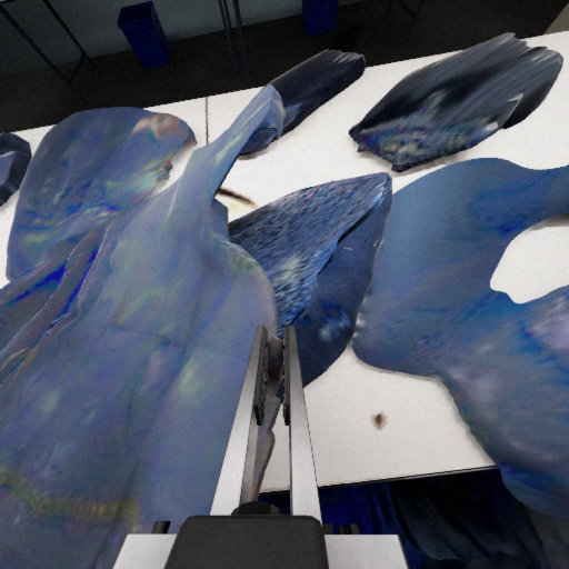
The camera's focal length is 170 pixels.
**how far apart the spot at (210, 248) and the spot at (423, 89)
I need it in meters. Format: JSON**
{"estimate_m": 0.773}

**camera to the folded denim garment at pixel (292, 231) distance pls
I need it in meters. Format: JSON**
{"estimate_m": 0.352}

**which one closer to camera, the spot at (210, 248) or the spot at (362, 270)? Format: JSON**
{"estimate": "spot at (210, 248)"}

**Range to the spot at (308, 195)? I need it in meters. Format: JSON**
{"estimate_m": 0.398}

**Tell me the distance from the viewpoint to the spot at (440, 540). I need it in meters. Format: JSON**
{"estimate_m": 0.532}

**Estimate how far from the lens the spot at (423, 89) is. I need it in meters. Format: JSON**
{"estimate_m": 0.486}

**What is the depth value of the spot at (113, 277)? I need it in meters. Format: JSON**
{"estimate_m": 0.272}

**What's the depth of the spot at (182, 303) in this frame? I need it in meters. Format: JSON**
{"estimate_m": 0.205}

